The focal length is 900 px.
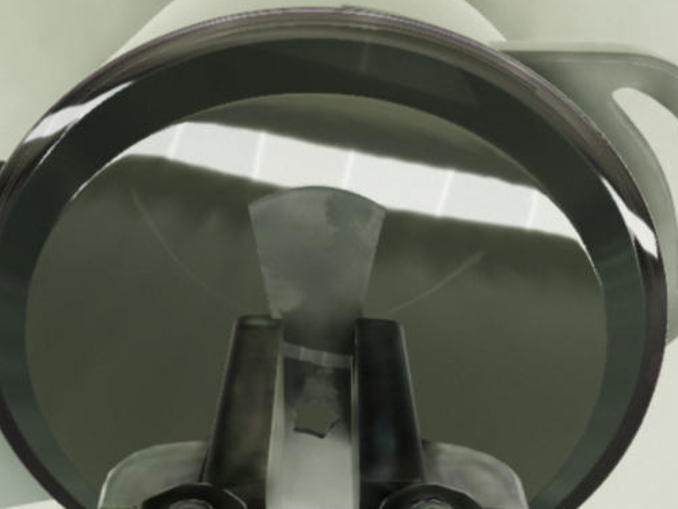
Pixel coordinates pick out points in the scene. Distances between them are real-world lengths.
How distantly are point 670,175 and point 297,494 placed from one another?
0.136 metres

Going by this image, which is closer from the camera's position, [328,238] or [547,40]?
[328,238]

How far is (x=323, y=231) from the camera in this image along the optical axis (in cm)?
12.7

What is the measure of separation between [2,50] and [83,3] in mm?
23

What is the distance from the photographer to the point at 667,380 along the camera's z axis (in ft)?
0.842

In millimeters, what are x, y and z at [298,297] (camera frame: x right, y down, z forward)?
(-6, 6, 127)

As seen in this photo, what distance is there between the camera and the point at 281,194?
127mm

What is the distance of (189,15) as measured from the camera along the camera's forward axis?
0.144m

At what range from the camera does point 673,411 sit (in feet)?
0.858

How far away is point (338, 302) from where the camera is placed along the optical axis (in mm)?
127

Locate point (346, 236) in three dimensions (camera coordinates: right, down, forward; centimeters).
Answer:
(0.1, -0.2, 12.7)

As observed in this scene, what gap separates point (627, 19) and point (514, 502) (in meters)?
0.147

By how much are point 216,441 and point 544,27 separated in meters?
0.145

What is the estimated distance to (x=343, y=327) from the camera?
0.421 ft

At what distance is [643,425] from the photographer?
26.4 cm

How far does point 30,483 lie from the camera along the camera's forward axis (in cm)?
17.5

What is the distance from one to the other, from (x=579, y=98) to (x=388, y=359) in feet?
0.169

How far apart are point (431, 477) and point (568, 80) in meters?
0.065

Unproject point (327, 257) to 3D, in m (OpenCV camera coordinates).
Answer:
(-0.002, 0.000, 0.127)
